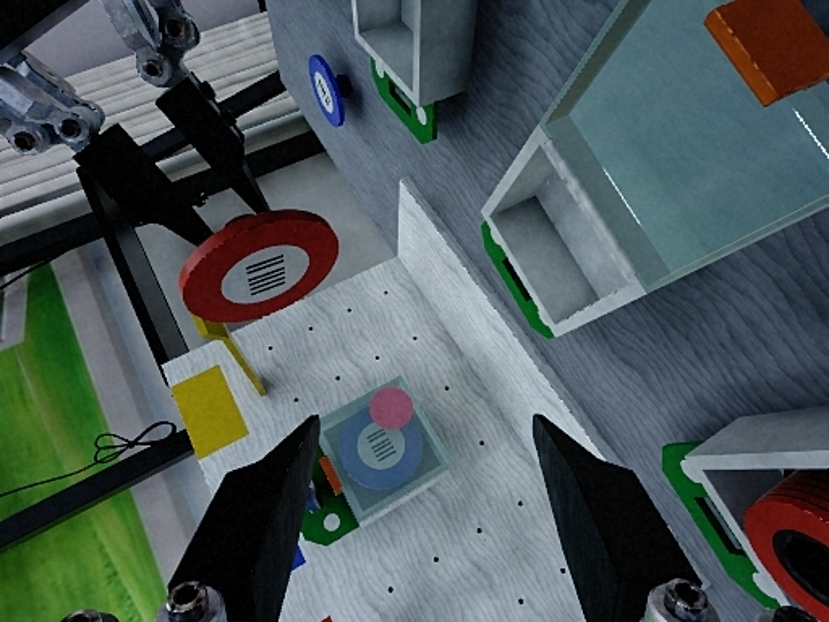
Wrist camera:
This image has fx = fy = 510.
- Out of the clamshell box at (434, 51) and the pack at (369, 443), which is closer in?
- The clamshell box, I think.
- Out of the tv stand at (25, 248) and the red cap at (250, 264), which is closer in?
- The red cap, I think.
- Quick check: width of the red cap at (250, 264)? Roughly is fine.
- Around 2 in, I'd say.
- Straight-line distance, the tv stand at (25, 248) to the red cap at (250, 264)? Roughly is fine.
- Roughly 44 in.
